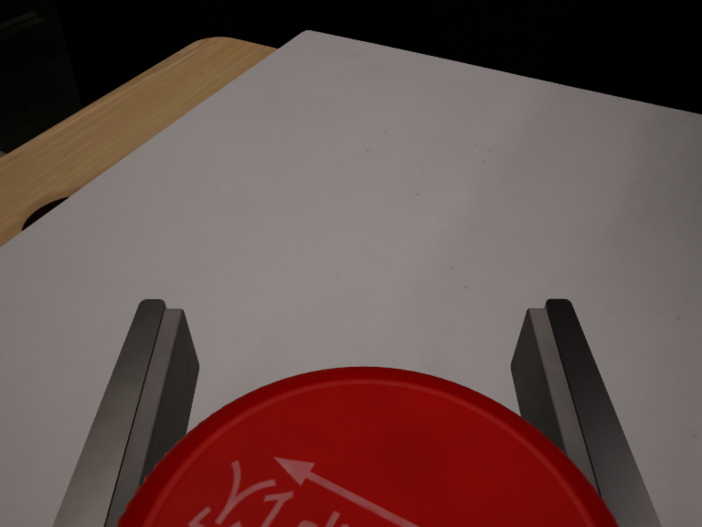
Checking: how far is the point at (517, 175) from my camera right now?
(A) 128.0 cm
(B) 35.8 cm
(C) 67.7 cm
B
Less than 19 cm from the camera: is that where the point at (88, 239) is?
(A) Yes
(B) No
B
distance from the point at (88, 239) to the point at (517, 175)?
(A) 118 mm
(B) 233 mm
B
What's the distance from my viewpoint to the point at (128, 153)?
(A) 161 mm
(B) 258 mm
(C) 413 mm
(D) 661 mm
C
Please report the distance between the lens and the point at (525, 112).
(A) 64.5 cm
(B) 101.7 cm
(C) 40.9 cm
C
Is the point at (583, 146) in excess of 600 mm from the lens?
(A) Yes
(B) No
B
